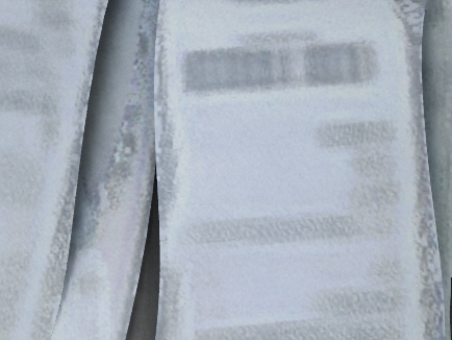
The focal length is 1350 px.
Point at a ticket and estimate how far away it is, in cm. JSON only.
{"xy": [340, 173], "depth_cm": 29.6}
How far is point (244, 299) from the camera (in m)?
0.301
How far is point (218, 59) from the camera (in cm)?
30.2
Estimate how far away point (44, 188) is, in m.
0.304
